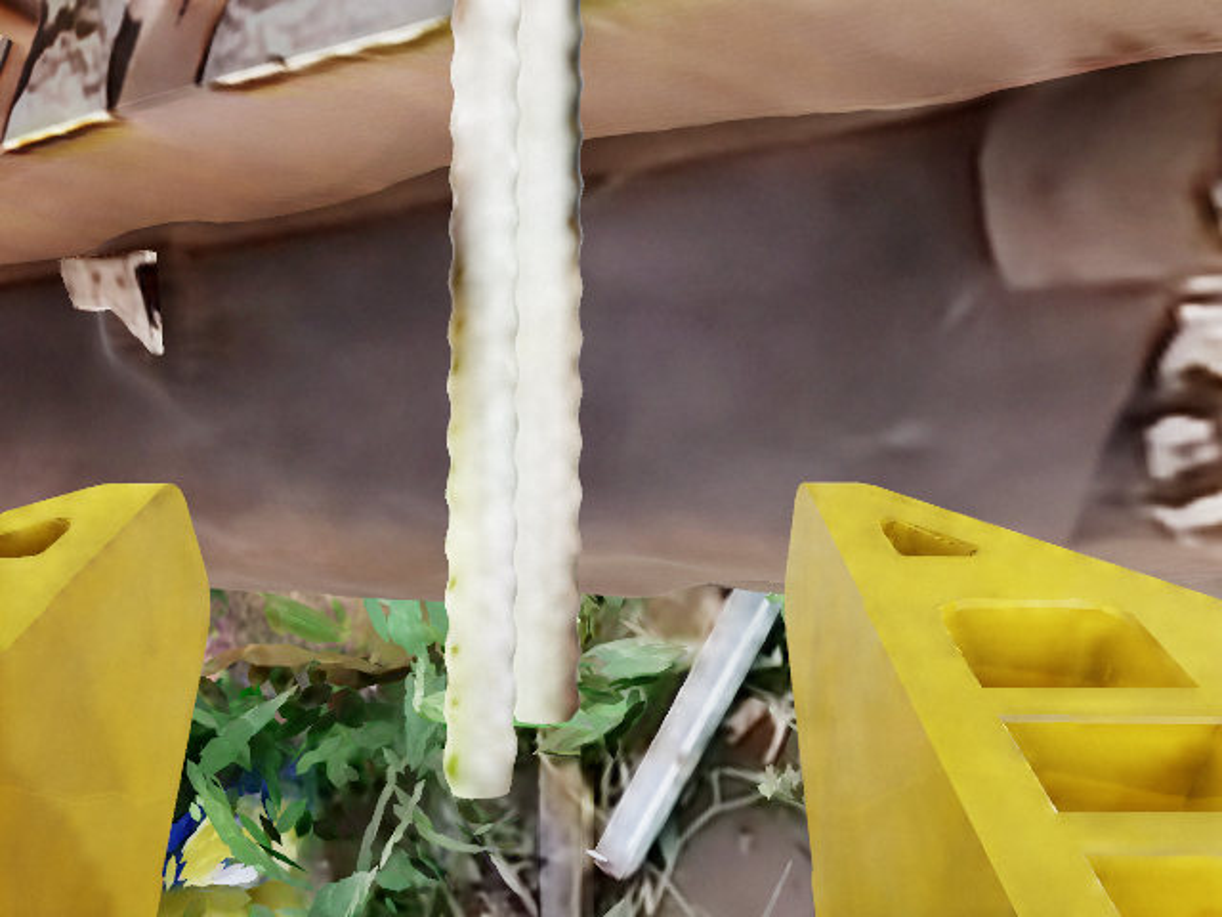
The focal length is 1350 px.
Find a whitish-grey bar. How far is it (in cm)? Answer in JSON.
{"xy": [718, 677], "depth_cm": 118.7}
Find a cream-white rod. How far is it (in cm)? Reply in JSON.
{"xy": [489, 321], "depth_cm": 16.0}
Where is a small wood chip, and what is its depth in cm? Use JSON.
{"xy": [119, 274], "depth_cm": 28.5}
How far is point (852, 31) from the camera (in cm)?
17.6
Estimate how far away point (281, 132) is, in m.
0.234
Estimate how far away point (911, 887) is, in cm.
6.9
